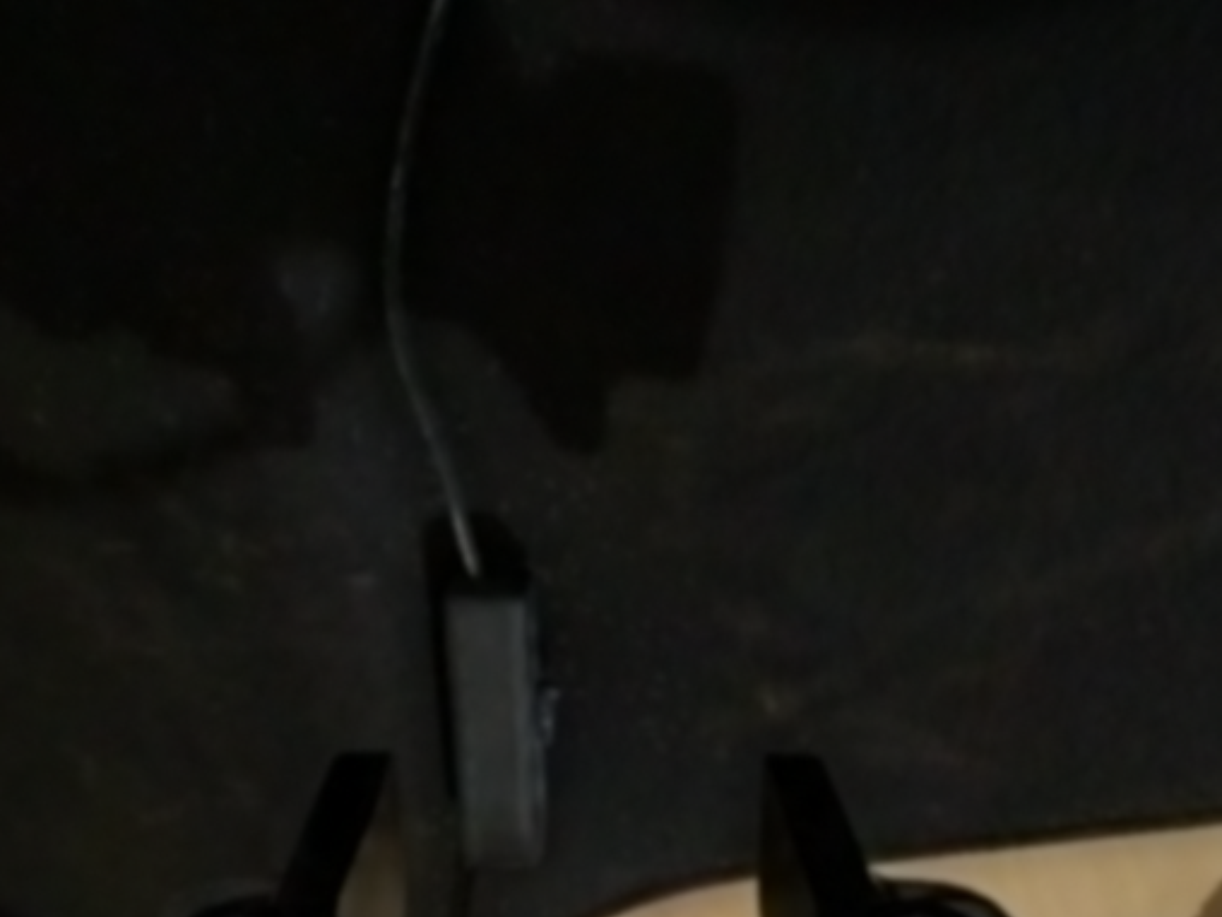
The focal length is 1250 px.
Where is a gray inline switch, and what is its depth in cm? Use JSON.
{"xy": [511, 783], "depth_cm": 23.2}
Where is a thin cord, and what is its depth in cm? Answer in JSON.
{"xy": [393, 239], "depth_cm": 22.0}
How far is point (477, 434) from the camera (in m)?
0.23
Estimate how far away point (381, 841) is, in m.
0.14
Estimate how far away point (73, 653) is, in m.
0.27
